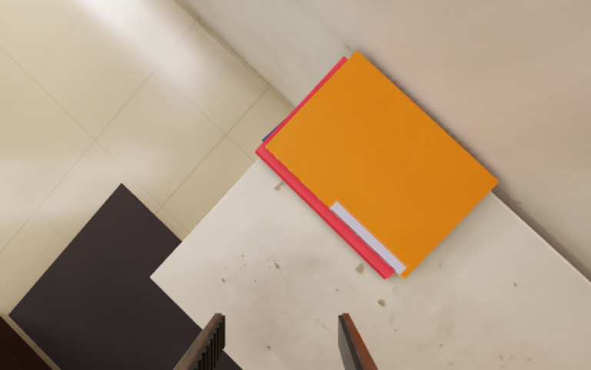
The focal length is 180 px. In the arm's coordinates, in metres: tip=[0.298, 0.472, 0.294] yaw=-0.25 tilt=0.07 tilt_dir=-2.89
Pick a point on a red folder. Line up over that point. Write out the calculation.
Red folder: at (299, 191)
Going straight down, the gripper lands at: (297, 230)
Error right in the image ~ 0.004 m
Error up in the image ~ 0.081 m
Image right, in the arm's axes = (cos(yaw), sin(yaw)) = (cos(-0.25), sin(-0.25)) = (0.969, -0.247)
Image up, in the arm's axes = (-sin(yaw), cos(yaw)) = (0.247, 0.969)
Move = error right * image right + error up * image up = 0.004 * (0.969, -0.247) + 0.081 * (0.247, 0.969) = (0.024, 0.078) m
New position = tip + move = (0.298, 0.472) + (0.024, 0.078) = (0.322, 0.550) m
Length of the move = sqrt(0.024**2 + 0.078**2) = 0.082 m
Lined up before the move (within 0.02 m)? 0.082 >= 0.02, so no
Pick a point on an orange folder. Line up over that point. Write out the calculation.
Orange folder: at (377, 136)
Going straight down, the gripper lands at: (297, 230)
Error right in the image ~ 0.146 m
Error up in the image ~ 0.182 m
Image right, in the arm's axes = (cos(yaw), sin(yaw)) = (cos(-0.25), sin(-0.25)) = (0.969, -0.247)
Image up, in the arm's axes = (-sin(yaw), cos(yaw)) = (0.247, 0.969)
Move = error right * image right + error up * image up = 0.146 * (0.969, -0.247) + 0.182 * (0.247, 0.969) = (0.186, 0.140) m
New position = tip + move = (0.298, 0.472) + (0.186, 0.140) = (0.484, 0.612) m
Length of the move = sqrt(0.186**2 + 0.140**2) = 0.233 m
Lined up before the move (within 0.02 m)? 0.233 >= 0.02, so no
